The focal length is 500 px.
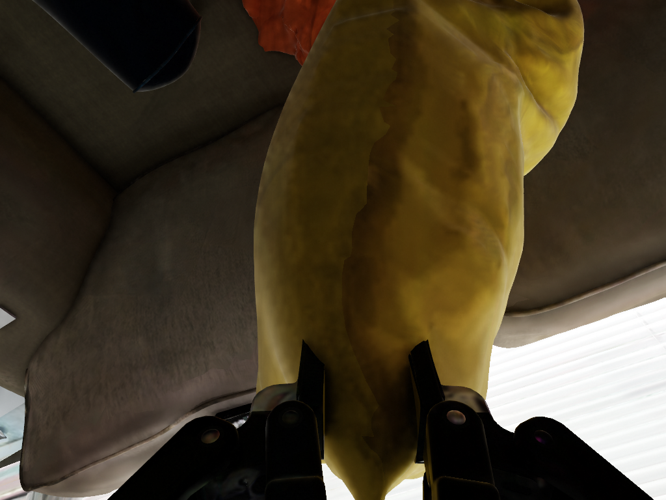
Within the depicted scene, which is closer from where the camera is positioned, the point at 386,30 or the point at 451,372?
the point at 451,372

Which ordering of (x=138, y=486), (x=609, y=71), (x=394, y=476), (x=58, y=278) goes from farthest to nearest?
(x=58, y=278) → (x=609, y=71) → (x=394, y=476) → (x=138, y=486)

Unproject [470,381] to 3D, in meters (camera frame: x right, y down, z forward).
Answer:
(0.049, 0.047, 0.179)

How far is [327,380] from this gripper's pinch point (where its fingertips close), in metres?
0.027

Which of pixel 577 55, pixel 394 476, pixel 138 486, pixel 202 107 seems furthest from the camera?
pixel 202 107

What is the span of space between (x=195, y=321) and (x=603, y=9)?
64.9cm

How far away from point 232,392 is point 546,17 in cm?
53.5

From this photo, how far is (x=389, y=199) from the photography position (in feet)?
0.560

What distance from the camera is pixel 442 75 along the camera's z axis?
21.7 cm

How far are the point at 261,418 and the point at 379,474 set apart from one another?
32 mm

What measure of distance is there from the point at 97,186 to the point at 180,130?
20.6 centimetres

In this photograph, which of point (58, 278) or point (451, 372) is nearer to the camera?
point (451, 372)

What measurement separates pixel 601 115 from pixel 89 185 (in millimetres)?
826

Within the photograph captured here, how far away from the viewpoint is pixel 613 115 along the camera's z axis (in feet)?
1.831

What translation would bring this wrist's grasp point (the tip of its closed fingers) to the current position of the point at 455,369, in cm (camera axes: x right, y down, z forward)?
(3.2, 0.7, 0.2)

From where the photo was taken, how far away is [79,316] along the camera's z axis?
0.770 metres

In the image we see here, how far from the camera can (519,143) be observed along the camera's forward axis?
0.788ft

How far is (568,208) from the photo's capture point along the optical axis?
21.81 inches

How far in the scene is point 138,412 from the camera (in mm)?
664

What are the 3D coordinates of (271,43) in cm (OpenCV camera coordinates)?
(-9.6, -32.1, 77.6)

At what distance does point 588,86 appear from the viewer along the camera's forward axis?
1.909 feet

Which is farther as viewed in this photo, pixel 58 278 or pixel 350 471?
pixel 58 278

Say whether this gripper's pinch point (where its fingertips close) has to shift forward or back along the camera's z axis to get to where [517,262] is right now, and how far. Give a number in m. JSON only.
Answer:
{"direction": "forward", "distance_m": 0.066}

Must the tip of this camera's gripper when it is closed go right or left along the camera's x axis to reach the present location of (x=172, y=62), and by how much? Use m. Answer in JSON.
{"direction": "left", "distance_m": 0.218}

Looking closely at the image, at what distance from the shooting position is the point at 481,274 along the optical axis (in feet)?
0.583

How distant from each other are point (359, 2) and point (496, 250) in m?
0.150

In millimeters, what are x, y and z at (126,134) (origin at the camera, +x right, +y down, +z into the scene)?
(-368, -205, 887)
